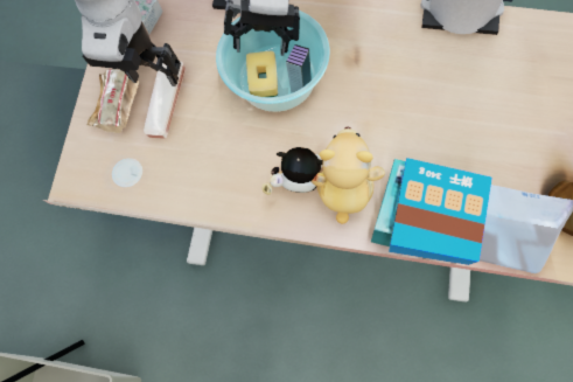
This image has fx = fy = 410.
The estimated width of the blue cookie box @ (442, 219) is 15 cm.
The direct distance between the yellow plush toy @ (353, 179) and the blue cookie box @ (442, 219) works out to 17 cm.
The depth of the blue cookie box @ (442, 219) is 69 cm.
